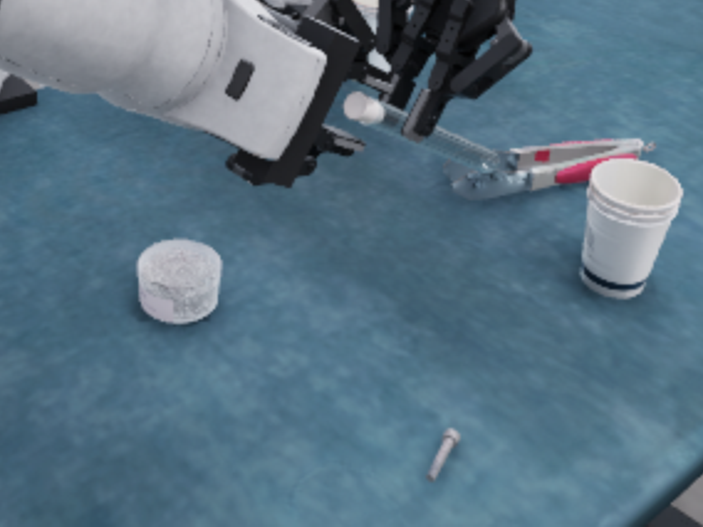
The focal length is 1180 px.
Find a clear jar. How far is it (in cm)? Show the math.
Pixel: (169, 305)
Edge pixels: (141, 303), (217, 301)
Span in the image = √((217 − 141)² + (303 − 301)²) = 76 px
Actual span ≈ 5.6 cm
Distance = focal length × actual span ÷ span in the image = 1180 × 5.6 ÷ 76 = 86.9 cm
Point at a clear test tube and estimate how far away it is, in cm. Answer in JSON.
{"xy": [466, 149], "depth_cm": 92.4}
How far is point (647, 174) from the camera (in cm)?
96.6
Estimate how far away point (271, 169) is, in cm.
63.5
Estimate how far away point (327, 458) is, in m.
0.783
